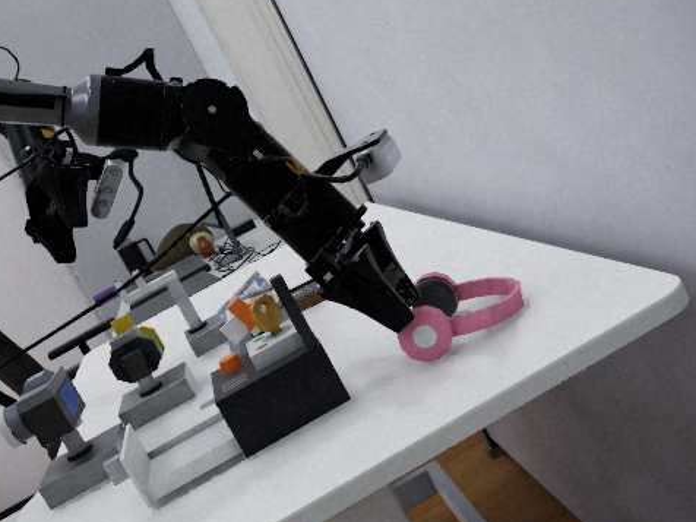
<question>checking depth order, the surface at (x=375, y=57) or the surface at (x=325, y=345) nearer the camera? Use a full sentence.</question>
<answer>Depth-wise, of the surface at (x=375, y=57) and the surface at (x=325, y=345), the nearer is the surface at (x=325, y=345).</answer>
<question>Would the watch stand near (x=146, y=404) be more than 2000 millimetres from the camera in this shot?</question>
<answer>no</answer>
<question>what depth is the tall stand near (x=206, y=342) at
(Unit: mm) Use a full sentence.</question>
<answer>The tall stand near (x=206, y=342) lies at roughly 1290 millimetres from the camera.</answer>
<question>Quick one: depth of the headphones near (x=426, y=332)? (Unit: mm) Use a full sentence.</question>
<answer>The range from the camera to the headphones near (x=426, y=332) is 812 millimetres.</answer>
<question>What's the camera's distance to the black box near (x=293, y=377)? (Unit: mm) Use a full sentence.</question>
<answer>The camera sees the black box near (x=293, y=377) at a depth of 819 millimetres.</answer>
